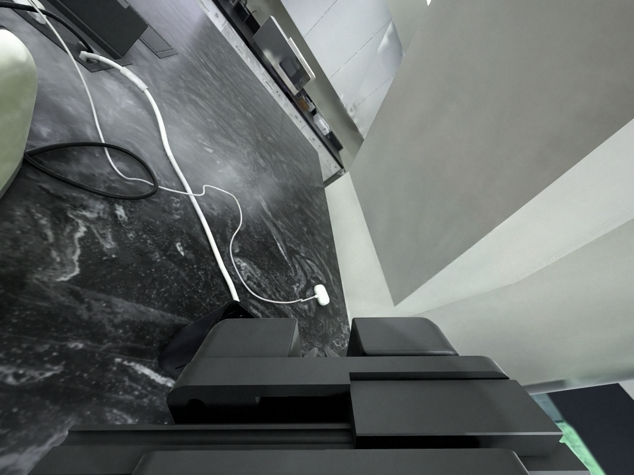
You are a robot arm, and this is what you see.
At what distance from the camera does the outlet cover lid at pixel (124, 31) appear?
[A] 254 mm [B] 427 mm [C] 1202 mm [D] 717 mm
B
At what distance from the camera does the white power cord at pixel (134, 78) appear?
[A] 841 mm [B] 388 mm
B
At what distance from the camera does the black cable at pixel (69, 144) appear?
[A] 463 mm [B] 276 mm
B
At what distance from the camera does point (182, 51) appear?
[A] 662 mm [B] 367 mm
A
At what distance from the camera does point (311, 255) appear?
[A] 1512 mm [B] 697 mm [C] 3280 mm
B
At what distance from the camera does point (41, 163) appear?
[A] 253 mm [B] 135 mm [C] 474 mm
A
